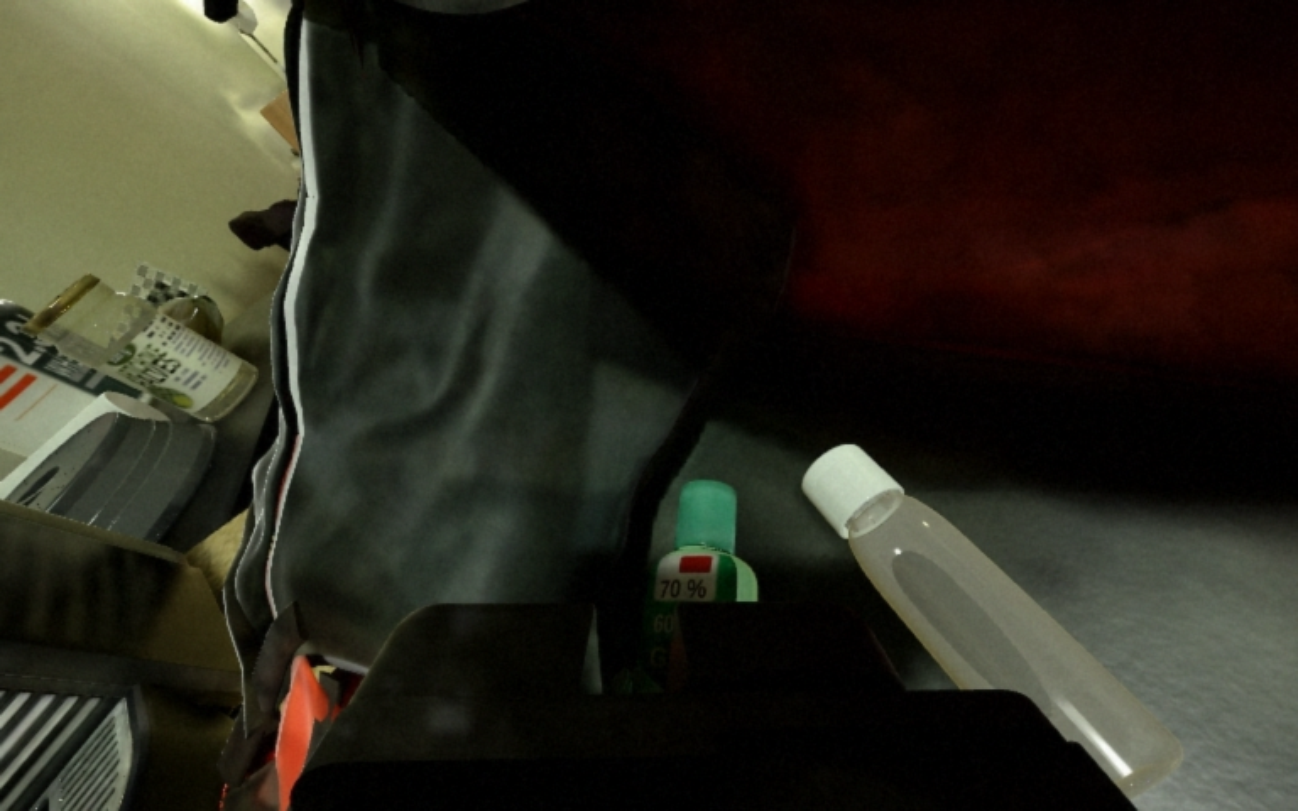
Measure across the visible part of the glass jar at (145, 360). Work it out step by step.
Actual span ≈ 9.0 cm
Endpoints: (133, 386), (166, 316)
Apparent span = √((166 - 133)² + (386 - 316)²) = 77 px
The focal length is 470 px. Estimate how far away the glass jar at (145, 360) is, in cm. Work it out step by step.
Distance = focal length × actual span / apparent span = 470 × 9.0 / 77 = 54.9 cm
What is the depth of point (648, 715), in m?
0.037
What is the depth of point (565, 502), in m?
0.143
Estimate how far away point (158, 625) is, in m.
0.267
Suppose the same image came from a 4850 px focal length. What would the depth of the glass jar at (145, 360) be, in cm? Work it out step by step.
Distance = focal length × actual span / apparent span = 4850 × 9.0 / 77 = 566.9 cm
